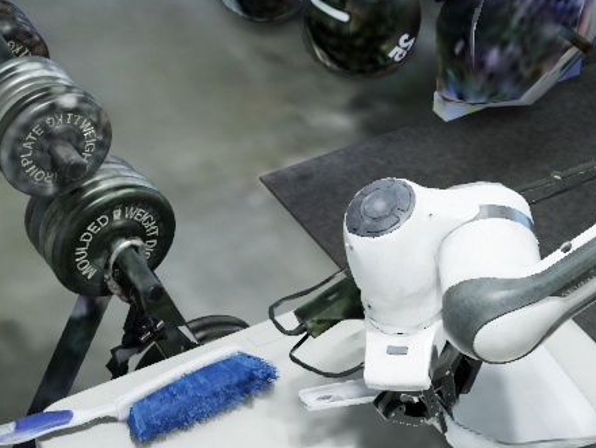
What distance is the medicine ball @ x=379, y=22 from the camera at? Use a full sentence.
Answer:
In camera coordinates, the medicine ball @ x=379, y=22 has a depth of 3.83 m.
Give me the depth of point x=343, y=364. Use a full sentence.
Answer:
The estimated depth of point x=343, y=364 from the camera is 2.05 m.
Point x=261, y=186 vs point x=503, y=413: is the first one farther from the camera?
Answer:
Yes
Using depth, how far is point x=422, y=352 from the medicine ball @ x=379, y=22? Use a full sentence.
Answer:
The distance of point x=422, y=352 from the medicine ball @ x=379, y=22 is about 2.16 m.
